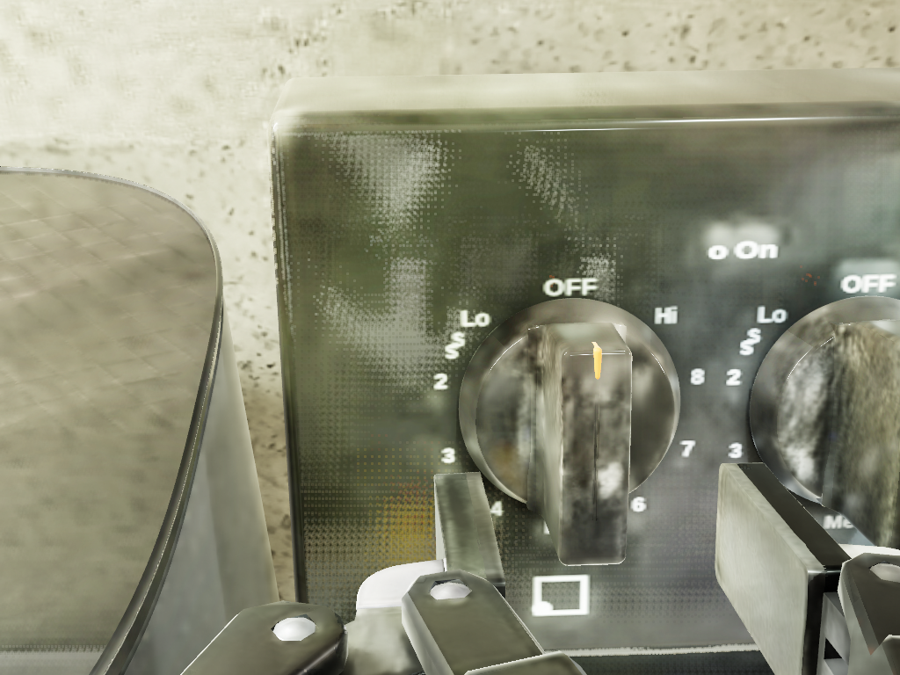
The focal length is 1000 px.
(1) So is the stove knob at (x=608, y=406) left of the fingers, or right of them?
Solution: right
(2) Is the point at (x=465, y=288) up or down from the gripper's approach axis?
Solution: up
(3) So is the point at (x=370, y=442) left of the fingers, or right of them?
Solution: left
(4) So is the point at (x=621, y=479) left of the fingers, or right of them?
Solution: right
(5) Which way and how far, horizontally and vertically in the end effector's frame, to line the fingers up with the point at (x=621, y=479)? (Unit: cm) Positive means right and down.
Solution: (1.4, 1.0)
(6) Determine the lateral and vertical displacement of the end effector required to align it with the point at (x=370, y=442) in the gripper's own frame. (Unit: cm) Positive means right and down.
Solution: (-4.0, 1.6)
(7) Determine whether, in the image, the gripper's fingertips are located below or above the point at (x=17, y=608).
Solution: Above
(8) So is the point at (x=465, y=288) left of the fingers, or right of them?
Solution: left
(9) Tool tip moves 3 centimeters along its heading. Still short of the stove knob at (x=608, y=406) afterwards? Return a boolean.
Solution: True
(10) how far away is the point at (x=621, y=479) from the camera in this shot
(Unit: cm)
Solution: 21.1
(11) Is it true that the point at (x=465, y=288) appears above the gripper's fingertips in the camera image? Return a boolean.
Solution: True
